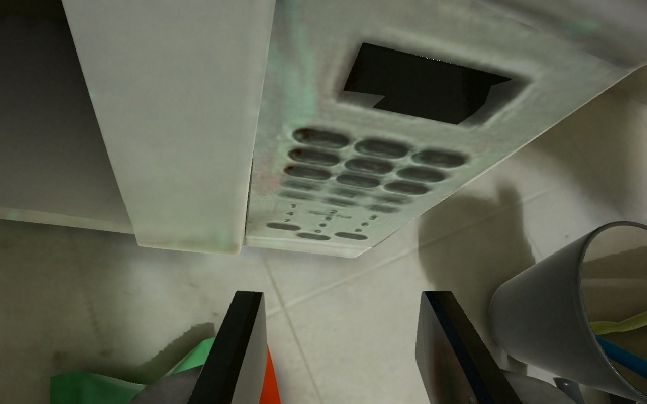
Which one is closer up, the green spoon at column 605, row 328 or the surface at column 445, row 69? surface at column 445, row 69
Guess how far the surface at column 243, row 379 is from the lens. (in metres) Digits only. 0.071
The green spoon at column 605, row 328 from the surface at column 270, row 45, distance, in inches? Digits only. 10.8
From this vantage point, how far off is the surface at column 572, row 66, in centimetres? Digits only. 7.8
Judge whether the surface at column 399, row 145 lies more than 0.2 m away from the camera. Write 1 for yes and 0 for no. 0
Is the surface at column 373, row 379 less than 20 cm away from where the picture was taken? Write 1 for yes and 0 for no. 0
